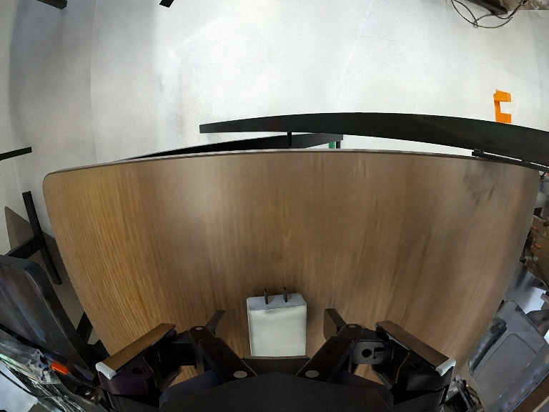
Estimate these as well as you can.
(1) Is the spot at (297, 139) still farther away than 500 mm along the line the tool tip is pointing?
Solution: No
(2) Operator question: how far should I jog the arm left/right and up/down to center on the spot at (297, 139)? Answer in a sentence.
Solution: It needs 41 mm to the right and 232 mm up.
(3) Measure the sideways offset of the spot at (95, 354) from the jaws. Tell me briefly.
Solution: Close to 269 mm to the left.
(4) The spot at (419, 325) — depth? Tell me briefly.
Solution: Approximately 182 mm.
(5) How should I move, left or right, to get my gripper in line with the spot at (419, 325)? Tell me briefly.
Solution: Right, I think.
